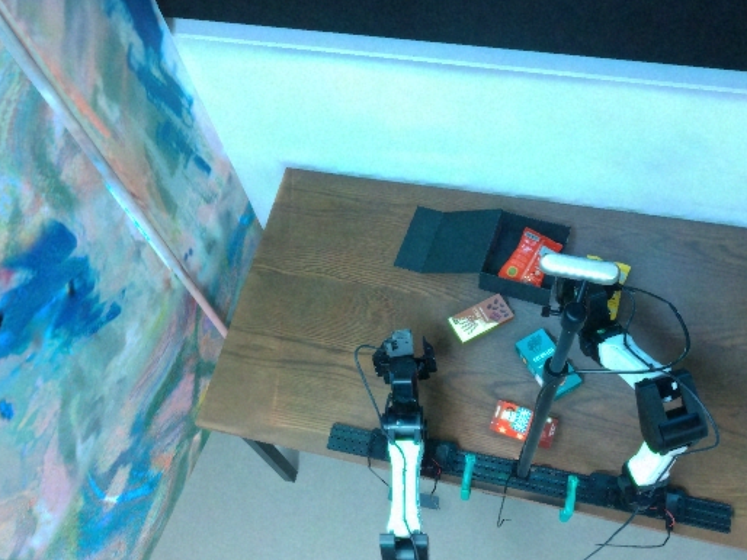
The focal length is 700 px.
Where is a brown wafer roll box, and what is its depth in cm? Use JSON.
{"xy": [477, 325], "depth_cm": 174.1}
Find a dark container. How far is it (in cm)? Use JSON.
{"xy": [442, 249], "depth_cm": 184.9}
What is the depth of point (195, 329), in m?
2.200
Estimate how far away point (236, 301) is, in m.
2.435
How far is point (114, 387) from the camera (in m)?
1.872
